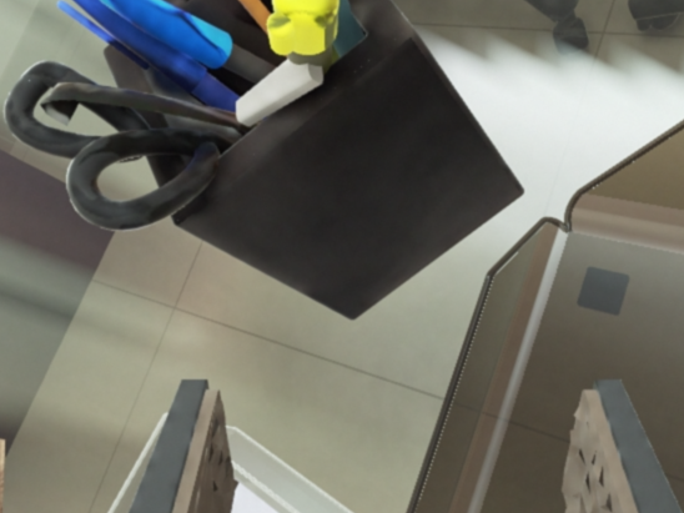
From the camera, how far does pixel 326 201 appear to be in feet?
0.702

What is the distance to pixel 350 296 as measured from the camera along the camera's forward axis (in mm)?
261

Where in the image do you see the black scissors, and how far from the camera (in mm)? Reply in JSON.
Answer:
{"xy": [117, 101], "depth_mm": 186}

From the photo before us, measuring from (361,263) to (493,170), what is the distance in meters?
0.053

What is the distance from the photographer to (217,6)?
23.0 centimetres

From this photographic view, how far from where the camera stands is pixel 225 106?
0.233 metres

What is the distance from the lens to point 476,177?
238 mm

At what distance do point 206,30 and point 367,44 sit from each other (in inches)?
2.47

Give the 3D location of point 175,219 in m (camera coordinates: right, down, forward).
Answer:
(-0.043, -0.010, 0.196)

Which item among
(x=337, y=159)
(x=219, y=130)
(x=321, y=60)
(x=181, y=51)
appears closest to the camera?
(x=321, y=60)

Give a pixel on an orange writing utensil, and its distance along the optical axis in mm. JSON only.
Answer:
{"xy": [252, 6], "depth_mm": 224}

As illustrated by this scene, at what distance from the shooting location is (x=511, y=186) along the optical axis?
25.1cm

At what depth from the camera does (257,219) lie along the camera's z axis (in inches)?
8.15

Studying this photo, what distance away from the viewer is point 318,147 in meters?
0.195

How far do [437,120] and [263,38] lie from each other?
0.242 ft

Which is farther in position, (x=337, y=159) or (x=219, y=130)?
(x=219, y=130)

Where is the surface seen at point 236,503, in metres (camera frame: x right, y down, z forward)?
(-0.033, 0.078, 0.239)

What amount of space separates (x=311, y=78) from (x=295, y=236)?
58mm

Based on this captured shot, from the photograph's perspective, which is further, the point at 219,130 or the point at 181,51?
the point at 219,130
